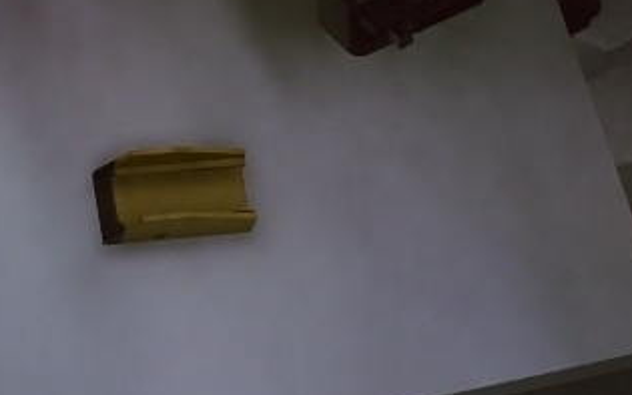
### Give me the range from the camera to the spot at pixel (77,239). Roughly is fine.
1.5 m

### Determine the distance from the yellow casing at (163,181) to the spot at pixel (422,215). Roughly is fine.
0.1 m

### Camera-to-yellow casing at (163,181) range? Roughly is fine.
1.5 m

